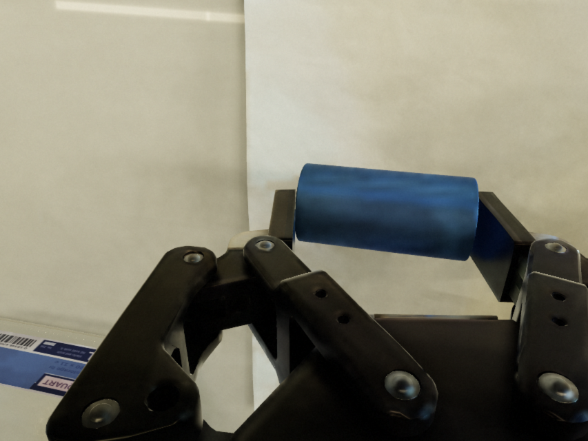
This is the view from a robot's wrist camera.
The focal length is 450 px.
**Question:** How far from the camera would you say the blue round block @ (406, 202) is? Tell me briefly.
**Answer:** Maybe 14.7 cm.

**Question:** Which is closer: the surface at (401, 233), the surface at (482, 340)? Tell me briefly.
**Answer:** That would be the surface at (482, 340).

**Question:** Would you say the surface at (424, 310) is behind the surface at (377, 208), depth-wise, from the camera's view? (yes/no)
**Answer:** yes

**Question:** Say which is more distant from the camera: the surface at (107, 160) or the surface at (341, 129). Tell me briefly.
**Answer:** Farther: the surface at (107, 160)

